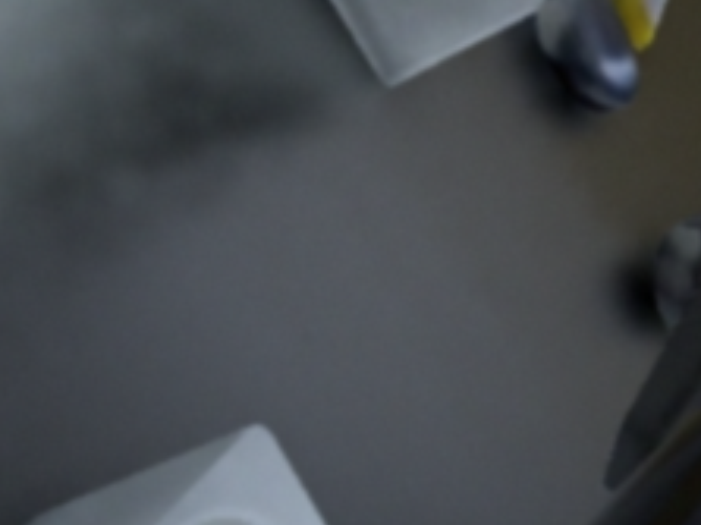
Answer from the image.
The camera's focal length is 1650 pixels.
Checking point (510, 95) against point (394, 290), the farther from the camera turns out to be point (510, 95).
The distance from the camera to point (425, 212) comes out to 54 cm.
Along the camera's viewing axis, point (319, 234) is 48 cm out.
